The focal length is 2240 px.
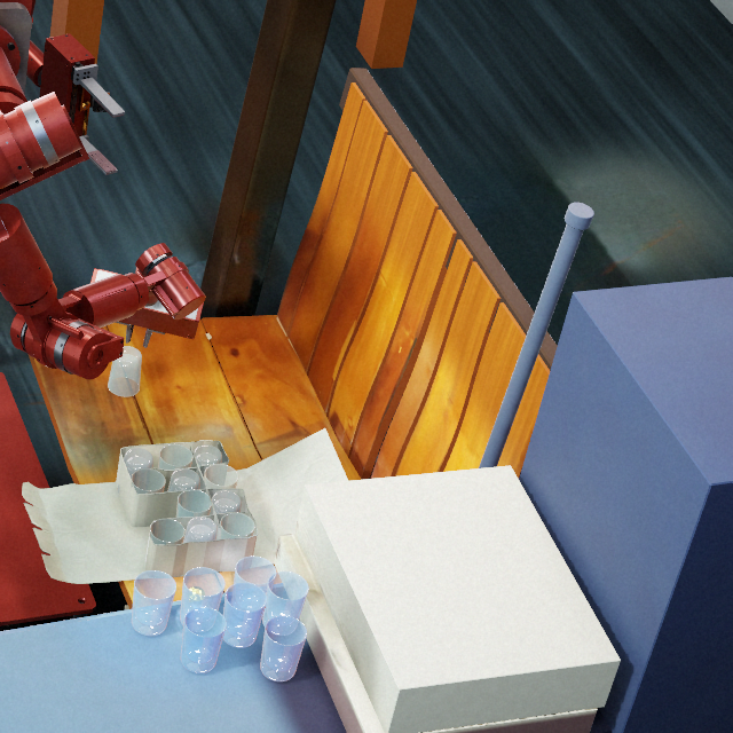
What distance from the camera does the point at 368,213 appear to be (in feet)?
11.02

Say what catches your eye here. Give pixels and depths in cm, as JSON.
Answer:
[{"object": "glass", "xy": [198, 623], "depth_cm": 260.1}, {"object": "clear cup", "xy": [162, 535], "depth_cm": 314.9}]

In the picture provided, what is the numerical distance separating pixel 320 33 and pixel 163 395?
0.69m

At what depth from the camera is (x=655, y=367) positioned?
253.7cm

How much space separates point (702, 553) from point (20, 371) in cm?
195.8

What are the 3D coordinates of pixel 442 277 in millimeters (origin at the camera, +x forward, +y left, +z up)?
(3166, -108, 125)

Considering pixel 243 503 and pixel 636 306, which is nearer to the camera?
pixel 636 306

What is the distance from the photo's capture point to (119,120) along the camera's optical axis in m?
4.86

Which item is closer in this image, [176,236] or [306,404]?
[306,404]

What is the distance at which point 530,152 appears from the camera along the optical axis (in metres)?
5.05

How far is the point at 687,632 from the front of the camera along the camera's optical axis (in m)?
2.54

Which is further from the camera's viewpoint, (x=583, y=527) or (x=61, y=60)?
(x=61, y=60)

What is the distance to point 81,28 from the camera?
486.0cm

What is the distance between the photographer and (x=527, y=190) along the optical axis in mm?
4926

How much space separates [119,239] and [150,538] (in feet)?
4.94

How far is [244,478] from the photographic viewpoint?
10.906 feet

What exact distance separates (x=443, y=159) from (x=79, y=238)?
90.8cm

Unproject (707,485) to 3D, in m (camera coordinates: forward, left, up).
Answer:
(2.393, -0.364, -0.127)
